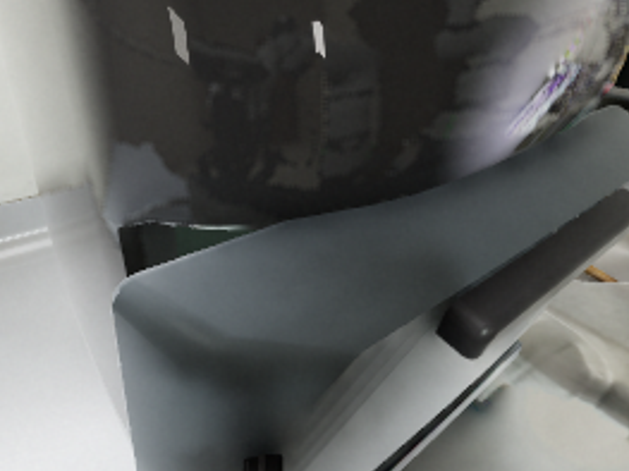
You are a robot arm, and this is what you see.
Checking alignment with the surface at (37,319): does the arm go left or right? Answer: left
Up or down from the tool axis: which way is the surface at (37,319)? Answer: down
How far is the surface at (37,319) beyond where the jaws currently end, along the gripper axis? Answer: 27.2 cm
